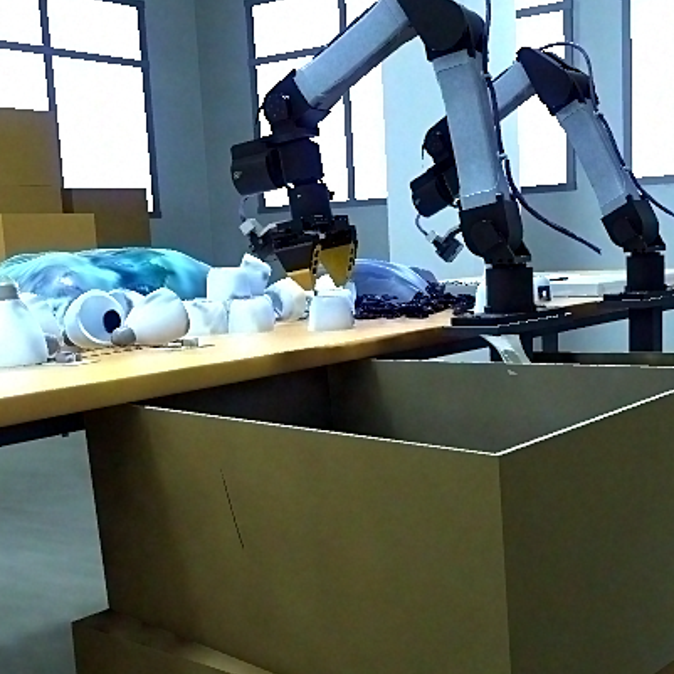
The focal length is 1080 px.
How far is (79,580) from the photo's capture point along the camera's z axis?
285.3 centimetres

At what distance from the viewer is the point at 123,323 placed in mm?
1420

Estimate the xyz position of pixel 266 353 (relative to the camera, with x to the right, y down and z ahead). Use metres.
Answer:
(-0.079, 0.020, 1.220)

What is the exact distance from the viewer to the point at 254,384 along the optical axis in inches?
52.45

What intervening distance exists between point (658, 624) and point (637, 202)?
39.61 inches

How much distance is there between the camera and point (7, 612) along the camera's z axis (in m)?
2.623

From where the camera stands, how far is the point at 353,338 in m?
1.361

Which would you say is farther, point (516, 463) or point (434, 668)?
point (434, 668)

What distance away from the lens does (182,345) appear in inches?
53.36

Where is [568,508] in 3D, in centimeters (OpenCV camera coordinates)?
(17.2, 12.7, 78.8)

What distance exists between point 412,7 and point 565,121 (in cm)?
51.1

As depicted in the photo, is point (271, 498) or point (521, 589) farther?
point (271, 498)

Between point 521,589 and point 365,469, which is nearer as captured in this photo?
point 521,589

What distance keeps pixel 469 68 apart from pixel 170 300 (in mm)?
481

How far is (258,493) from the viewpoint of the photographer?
0.935 metres

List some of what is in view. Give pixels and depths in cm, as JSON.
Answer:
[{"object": "cardboard box", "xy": [503, 483], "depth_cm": 72.6}]

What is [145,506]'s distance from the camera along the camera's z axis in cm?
108.3

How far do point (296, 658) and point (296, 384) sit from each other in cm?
51.0
